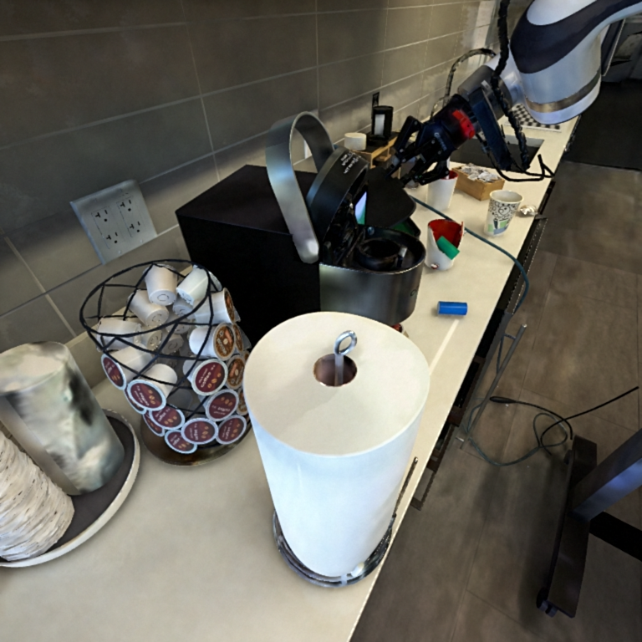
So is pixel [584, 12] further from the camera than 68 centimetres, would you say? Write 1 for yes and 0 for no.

0

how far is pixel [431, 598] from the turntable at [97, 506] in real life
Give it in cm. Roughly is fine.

109

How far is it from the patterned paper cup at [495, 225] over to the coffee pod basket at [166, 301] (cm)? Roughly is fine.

93

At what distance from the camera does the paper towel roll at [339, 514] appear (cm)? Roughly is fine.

29

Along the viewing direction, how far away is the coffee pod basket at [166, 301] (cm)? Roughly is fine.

52

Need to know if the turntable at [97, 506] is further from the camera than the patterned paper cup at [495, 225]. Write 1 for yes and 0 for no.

0

